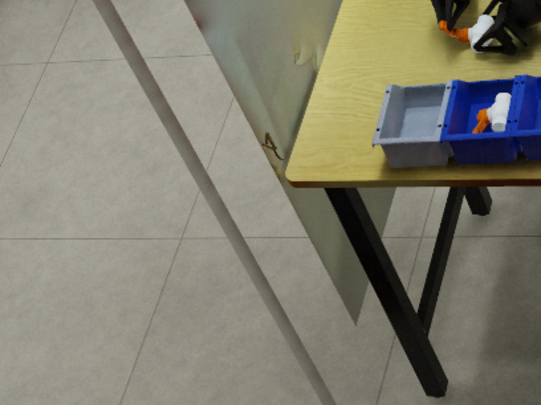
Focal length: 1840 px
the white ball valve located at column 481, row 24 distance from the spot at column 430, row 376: 0.79m
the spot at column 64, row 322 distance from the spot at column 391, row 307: 1.02m
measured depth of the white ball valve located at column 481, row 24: 3.29m
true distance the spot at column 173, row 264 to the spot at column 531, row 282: 0.87m
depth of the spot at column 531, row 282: 3.89m
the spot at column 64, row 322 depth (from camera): 4.29m
